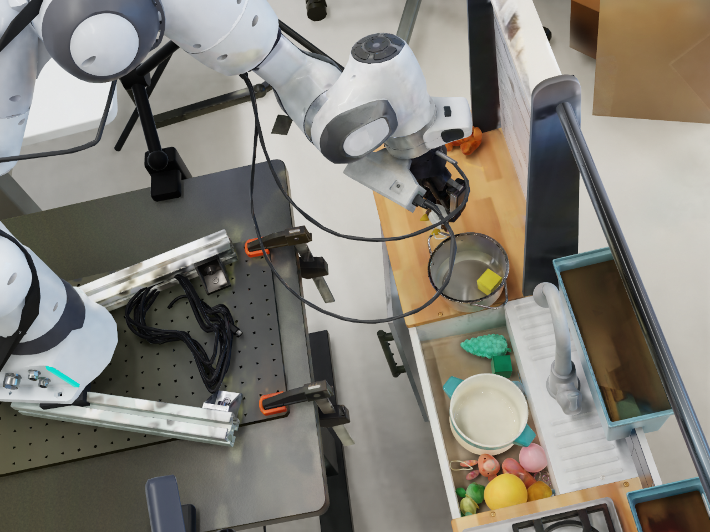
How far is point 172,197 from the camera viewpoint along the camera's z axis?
5.056 feet

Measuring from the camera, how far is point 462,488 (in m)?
1.423

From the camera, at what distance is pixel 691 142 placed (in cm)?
223.9

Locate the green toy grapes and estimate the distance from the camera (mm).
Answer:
(480, 348), 1544 mm

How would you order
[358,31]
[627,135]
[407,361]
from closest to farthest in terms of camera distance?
[407,361] → [627,135] → [358,31]

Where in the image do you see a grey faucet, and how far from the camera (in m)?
(563, 367), 1.316 m

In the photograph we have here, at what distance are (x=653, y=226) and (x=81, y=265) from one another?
51.73 inches

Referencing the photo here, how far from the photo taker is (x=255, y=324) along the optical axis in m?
1.397

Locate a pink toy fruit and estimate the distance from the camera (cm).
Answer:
(537, 461), 142.0 cm

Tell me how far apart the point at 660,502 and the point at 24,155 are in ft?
2.859

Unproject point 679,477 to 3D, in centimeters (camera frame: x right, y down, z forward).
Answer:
(66.1, 43.1, 187.2)

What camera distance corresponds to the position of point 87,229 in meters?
1.551

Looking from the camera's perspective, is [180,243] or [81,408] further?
[180,243]

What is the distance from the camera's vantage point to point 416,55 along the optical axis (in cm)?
252.3

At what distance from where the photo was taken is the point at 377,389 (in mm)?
2080

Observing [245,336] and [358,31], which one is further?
[358,31]

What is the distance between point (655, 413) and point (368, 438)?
91.6 cm

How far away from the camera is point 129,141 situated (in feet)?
8.401

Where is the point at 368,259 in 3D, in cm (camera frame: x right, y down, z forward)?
(3.2, -1.6, 224.5)

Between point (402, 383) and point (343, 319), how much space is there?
838 millimetres
